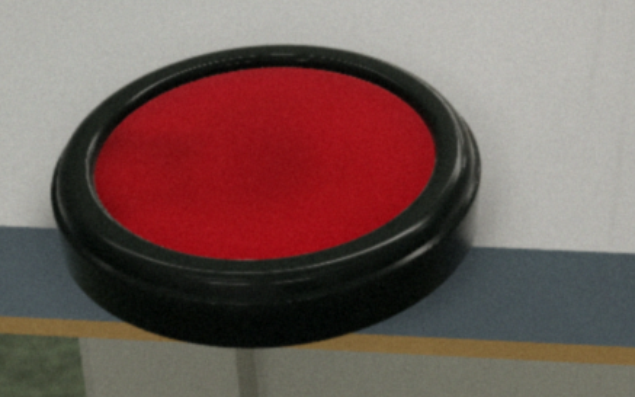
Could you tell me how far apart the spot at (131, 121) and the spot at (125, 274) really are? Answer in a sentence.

The distance separating the spot at (131, 121) and the spot at (125, 274) is roughly 0.039m.

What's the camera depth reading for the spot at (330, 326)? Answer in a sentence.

The z-distance from the camera to the spot at (330, 326) is 0.402m.

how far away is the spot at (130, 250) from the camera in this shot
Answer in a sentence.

Looking through the camera, the spot at (130, 250) is about 0.404m away.

